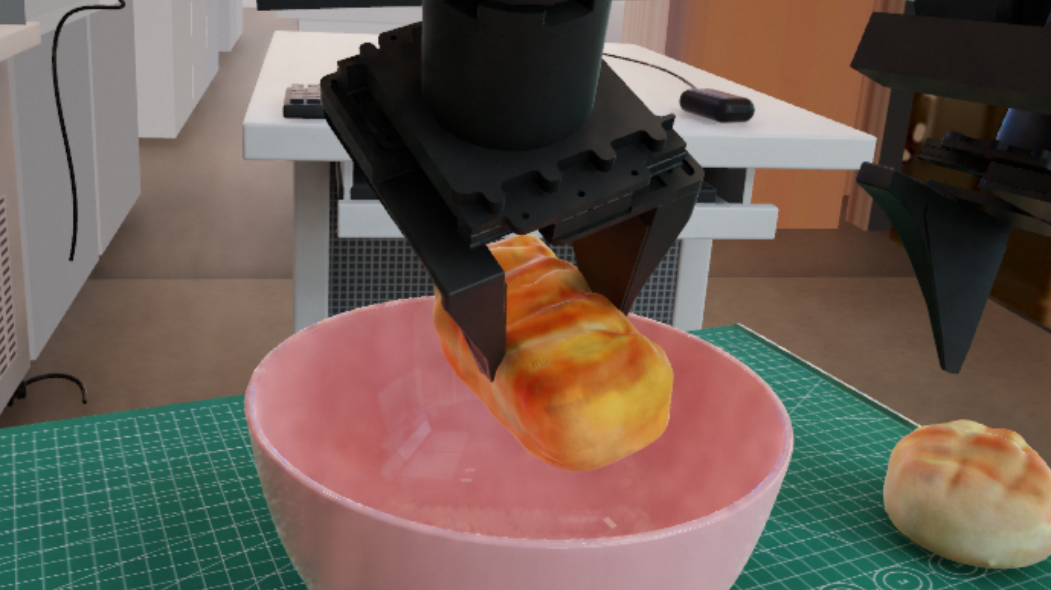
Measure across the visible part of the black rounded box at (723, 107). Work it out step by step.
Real size ≈ 10.0 cm
Edges: (680, 96), (753, 115)
Size in pixels = √((753 − 680)² + (115 − 96)²) = 75 px
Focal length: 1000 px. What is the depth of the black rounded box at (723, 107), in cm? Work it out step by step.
Depth = focal length × real size / size in pixels = 1000 × 10.0 / 75 = 133.3 cm
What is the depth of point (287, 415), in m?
0.401
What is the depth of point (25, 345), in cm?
208.3
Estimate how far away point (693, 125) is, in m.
1.230
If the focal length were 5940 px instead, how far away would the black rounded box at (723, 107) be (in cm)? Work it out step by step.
Depth = focal length × real size / size in pixels = 5940 × 10.0 / 75 = 792.0 cm
